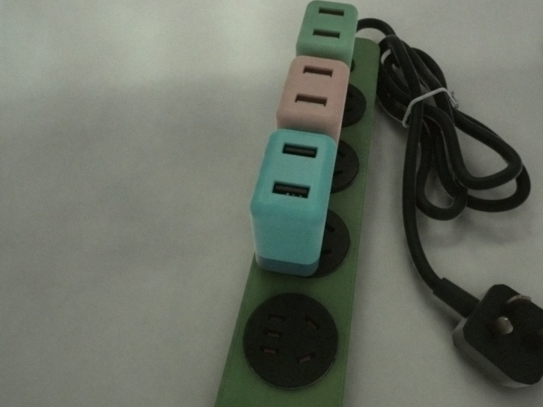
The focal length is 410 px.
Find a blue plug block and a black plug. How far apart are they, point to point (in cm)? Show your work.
Blue plug block: at (283, 220), depth ≈ 13.4 cm
Black plug: at (489, 330), depth ≈ 17.4 cm
Gap across the image ≈ 9.8 cm
Depth gap = 17.4 - 13.4 = 4.0 cm
Straight-line distance = sqrt(gap across the image^2 + depth gap^2) = sqrt(9.8^2 + 4.0^2) = 10.6 cm
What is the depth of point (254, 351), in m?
0.15
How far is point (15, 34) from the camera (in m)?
0.30
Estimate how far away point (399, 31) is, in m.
0.32
